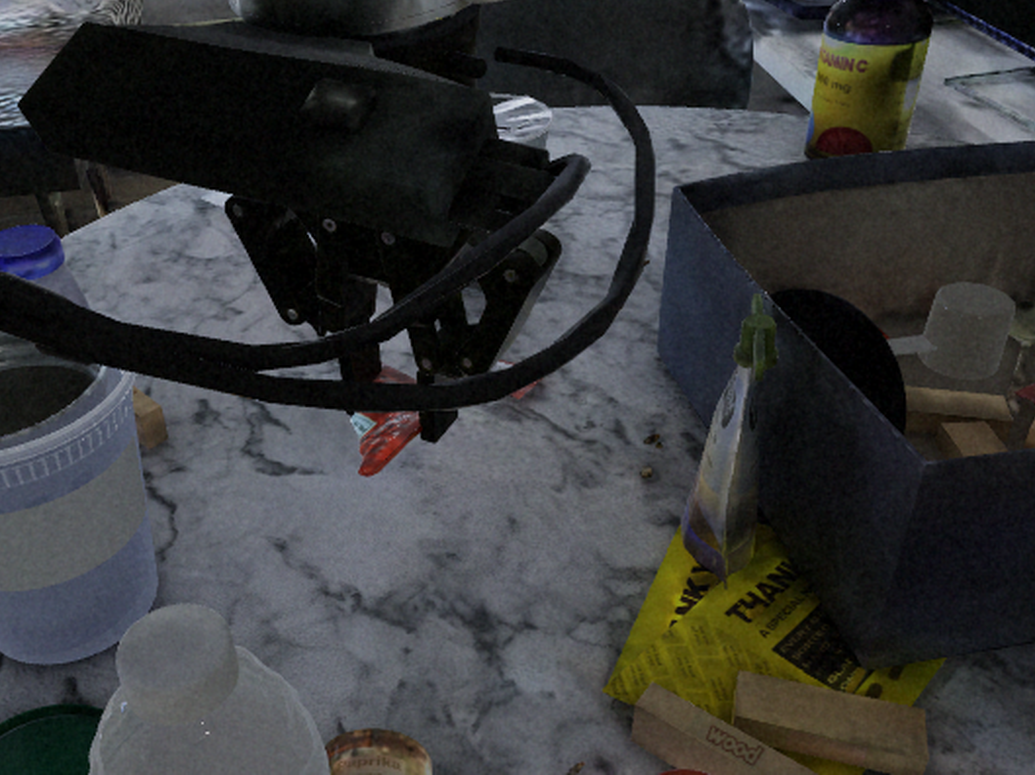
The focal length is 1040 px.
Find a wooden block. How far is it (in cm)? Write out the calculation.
Pixel: (834, 738)
Edge pixels: (824, 759), (838, 691)
Span in pixels = √((838 - 824)² + (759 - 691)²) = 69 px
Real span ≈ 2.9 cm
Depth = focal length · real span / span in pixels = 1040 · 2.9 / 69 = 43.7 cm
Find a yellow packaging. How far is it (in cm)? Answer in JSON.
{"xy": [666, 599], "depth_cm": 50.2}
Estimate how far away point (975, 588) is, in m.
0.446
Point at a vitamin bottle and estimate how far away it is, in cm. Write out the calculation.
Pixel: (869, 94)
Edge pixels: (818, 68), (919, 85)
Span in pixels = √((919 - 818)² + (85 - 68)²) = 102 px
Real span ≈ 8.0 cm
Depth = focal length · real span / span in pixels = 1040 · 8.0 / 102 = 81.6 cm
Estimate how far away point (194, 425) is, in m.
0.646
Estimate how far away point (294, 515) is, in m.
0.574
